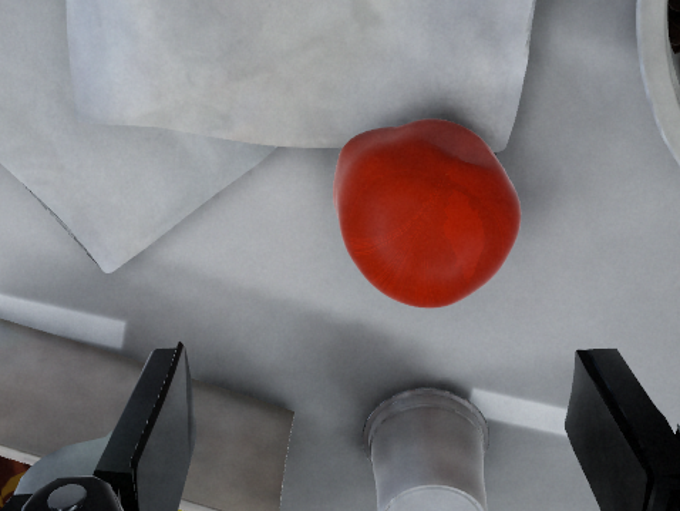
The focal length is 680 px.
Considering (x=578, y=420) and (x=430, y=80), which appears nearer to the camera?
(x=578, y=420)

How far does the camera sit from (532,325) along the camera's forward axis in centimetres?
25.6

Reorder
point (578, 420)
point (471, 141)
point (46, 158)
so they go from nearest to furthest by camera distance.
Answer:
point (578, 420)
point (471, 141)
point (46, 158)

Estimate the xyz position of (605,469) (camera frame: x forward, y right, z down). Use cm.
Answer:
(11.6, 4.6, 3.7)

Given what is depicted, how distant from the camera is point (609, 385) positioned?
4.63 inches

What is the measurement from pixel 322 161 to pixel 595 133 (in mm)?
92

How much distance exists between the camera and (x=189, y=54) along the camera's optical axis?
182mm

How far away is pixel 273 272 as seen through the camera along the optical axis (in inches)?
9.80

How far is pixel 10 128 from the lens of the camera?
0.737 ft

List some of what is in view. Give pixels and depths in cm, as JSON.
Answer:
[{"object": "small white cup", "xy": [427, 450], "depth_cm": 23.9}]

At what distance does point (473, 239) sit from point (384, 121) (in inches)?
1.99

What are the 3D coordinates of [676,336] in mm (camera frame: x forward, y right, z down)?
(257, 128, 31)

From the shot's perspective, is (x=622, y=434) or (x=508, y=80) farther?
(x=508, y=80)

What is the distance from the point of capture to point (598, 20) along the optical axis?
21.3cm

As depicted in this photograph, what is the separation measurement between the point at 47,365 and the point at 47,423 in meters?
0.03

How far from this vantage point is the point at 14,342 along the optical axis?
0.25 metres

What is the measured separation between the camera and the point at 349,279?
0.819 ft

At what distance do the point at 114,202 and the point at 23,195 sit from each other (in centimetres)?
3.3
